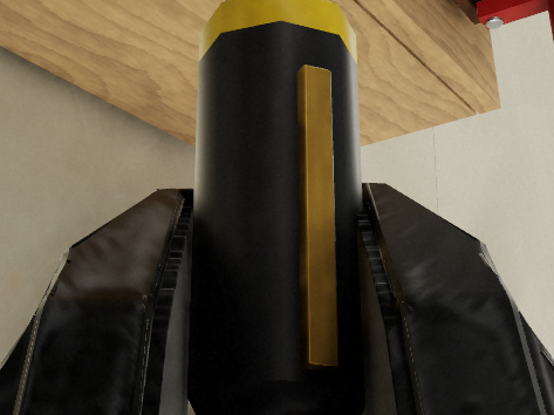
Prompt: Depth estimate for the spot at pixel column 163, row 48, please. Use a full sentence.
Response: The range from the camera to the spot at pixel column 163, row 48 is 0.205 meters.

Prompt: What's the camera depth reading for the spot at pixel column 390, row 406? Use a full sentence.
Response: In this image, the depth of the spot at pixel column 390, row 406 is roughly 0.059 meters.

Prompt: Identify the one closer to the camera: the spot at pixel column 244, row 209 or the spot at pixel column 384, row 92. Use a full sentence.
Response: The spot at pixel column 244, row 209 and the spot at pixel column 384, row 92 differ in depth, and the closer of them is the spot at pixel column 244, row 209.

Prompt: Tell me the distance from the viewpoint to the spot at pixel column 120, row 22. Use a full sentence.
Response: Relative to the camera, the spot at pixel column 120, row 22 sits at a depth of 0.194 meters.

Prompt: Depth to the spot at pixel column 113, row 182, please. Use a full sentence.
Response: Seen from the camera, the spot at pixel column 113, row 182 lies at a depth of 0.227 meters.

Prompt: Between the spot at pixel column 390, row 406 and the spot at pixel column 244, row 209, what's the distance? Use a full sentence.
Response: Measured point to point, the spot at pixel column 390, row 406 and the spot at pixel column 244, row 209 are 0.025 meters apart.

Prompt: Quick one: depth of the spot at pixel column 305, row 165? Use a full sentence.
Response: The camera depth at the spot at pixel column 305, row 165 is 0.078 meters.

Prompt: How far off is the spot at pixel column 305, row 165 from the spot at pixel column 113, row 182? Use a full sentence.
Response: The spot at pixel column 113, row 182 and the spot at pixel column 305, row 165 are 0.155 meters apart.

